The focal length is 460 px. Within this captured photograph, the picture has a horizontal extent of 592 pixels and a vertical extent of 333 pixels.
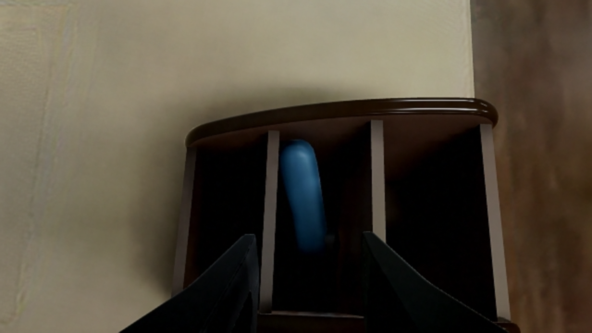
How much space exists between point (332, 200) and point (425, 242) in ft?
0.218

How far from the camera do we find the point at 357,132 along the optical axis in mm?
227

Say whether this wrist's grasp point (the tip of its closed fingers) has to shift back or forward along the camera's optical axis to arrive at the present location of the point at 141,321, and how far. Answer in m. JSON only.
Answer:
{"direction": "back", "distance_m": 0.049}

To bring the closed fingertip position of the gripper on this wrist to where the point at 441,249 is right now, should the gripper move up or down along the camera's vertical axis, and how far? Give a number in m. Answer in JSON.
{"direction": "down", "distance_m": 0.023}

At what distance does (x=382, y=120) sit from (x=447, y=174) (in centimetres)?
6.1

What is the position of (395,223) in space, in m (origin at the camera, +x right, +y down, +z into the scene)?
(0.067, 0.038, 0.305)

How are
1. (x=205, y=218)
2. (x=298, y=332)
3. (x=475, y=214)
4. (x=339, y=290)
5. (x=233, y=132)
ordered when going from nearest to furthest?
(x=298, y=332), (x=475, y=214), (x=233, y=132), (x=339, y=290), (x=205, y=218)

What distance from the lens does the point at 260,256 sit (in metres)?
0.293

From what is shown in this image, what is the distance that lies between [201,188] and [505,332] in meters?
0.233

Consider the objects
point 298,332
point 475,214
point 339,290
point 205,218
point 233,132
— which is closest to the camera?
point 298,332

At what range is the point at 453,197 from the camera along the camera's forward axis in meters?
0.237

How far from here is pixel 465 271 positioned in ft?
0.716

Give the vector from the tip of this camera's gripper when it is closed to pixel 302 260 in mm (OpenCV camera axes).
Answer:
(0, 32, 146)

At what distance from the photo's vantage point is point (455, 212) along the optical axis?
9.20 inches

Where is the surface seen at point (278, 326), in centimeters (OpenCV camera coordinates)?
(-0.7, 6.6, 18.8)

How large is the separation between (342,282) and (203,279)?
195 millimetres

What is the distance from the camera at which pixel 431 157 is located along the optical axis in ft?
0.855

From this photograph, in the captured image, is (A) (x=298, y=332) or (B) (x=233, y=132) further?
(B) (x=233, y=132)

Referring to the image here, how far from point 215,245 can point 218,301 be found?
8.82 inches

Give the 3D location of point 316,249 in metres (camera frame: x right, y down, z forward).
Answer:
(0.012, 0.047, 0.256)

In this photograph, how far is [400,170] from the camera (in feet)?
0.944

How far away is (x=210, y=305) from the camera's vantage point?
0.239 ft

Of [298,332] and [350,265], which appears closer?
[298,332]

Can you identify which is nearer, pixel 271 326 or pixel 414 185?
pixel 271 326

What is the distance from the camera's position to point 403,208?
1.011 ft

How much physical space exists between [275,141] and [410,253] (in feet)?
0.435

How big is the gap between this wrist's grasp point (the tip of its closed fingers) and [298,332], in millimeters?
82
